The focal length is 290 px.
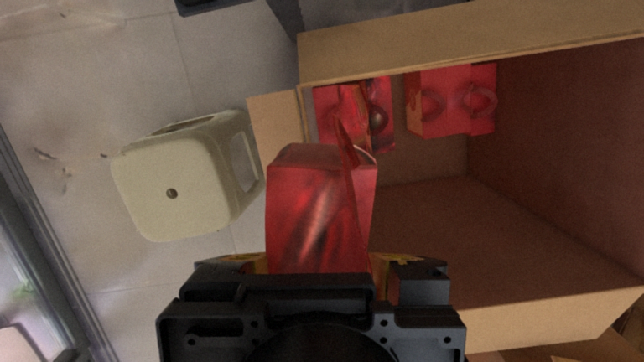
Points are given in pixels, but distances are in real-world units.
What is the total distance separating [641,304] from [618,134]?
1028 mm

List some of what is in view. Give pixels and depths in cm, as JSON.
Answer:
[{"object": "low stool", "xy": [199, 189], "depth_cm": 58.1}, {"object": "red gift box", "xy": [320, 240], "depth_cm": 16.1}]

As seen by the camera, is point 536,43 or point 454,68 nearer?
point 536,43

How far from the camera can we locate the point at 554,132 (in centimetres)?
52.0

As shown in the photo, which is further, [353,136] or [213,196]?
[353,136]

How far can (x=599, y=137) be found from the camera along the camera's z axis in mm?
436

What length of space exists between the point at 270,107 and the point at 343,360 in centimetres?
33.4

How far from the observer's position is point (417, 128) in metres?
0.74

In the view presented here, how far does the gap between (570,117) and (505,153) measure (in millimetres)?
197

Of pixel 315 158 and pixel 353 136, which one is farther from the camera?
pixel 353 136

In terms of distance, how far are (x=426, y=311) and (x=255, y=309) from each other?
5.6 cm

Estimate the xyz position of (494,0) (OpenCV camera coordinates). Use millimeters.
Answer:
(239, -250, 400)

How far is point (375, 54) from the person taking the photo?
331mm

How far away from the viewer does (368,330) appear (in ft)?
0.29

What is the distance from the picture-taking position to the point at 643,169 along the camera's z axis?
0.38 meters

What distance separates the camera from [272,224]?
0.520 ft

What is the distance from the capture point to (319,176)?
0.501 ft

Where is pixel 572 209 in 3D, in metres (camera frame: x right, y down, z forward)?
(0.438, 0.049, 0.506)
